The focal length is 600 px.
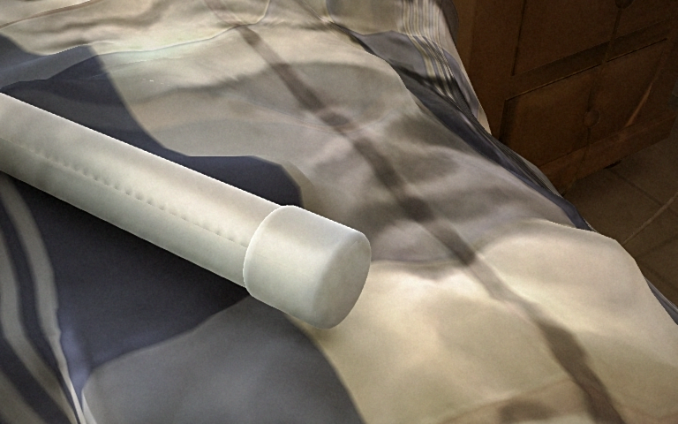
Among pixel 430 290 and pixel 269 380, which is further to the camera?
pixel 430 290

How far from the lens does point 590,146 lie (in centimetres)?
107.1

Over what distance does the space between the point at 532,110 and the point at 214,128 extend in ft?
2.49

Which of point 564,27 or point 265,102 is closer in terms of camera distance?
point 265,102

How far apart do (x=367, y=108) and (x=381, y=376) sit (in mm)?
134

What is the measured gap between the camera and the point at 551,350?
0.630ft

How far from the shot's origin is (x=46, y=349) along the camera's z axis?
0.517ft

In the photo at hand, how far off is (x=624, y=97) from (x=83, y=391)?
1.06 metres

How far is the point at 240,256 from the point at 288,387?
3.7 cm

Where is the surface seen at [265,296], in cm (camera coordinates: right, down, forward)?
(-2.0, 2.3, 16.4)

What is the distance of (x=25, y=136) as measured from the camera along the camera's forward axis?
0.20 m

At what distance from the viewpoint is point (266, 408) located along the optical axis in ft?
0.48

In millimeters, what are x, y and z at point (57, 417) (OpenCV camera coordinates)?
(-69, 50, 148)

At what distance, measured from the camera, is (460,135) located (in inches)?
11.97

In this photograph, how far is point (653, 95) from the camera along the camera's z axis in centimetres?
108.5

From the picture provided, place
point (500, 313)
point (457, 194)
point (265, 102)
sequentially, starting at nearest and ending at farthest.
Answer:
1. point (500, 313)
2. point (457, 194)
3. point (265, 102)

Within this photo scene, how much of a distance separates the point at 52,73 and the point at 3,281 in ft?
0.47

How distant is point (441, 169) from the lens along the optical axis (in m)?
0.25

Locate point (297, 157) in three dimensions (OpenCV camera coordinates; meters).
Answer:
(-0.017, -0.022, 0.243)

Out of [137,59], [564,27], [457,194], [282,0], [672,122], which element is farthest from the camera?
[672,122]

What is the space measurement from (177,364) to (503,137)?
0.84 m

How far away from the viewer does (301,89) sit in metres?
0.29

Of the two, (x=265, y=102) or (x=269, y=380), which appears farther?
(x=265, y=102)
